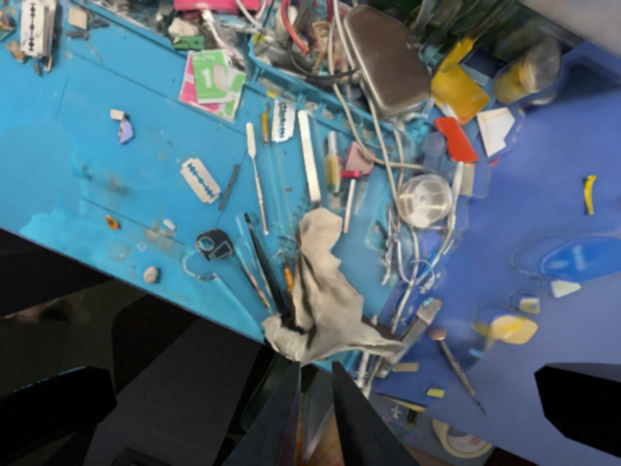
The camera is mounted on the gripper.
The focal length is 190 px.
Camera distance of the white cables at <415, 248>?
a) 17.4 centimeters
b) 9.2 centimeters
a)
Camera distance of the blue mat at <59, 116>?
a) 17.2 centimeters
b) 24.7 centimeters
a)
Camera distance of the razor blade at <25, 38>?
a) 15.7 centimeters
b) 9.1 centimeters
a)
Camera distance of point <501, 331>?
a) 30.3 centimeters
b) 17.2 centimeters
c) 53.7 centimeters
b)
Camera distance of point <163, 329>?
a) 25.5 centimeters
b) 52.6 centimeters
b)
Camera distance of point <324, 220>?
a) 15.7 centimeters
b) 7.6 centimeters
a)
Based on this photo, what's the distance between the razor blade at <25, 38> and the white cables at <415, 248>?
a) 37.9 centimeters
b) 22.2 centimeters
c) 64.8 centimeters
a)
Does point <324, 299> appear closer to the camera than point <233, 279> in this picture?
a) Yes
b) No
a)
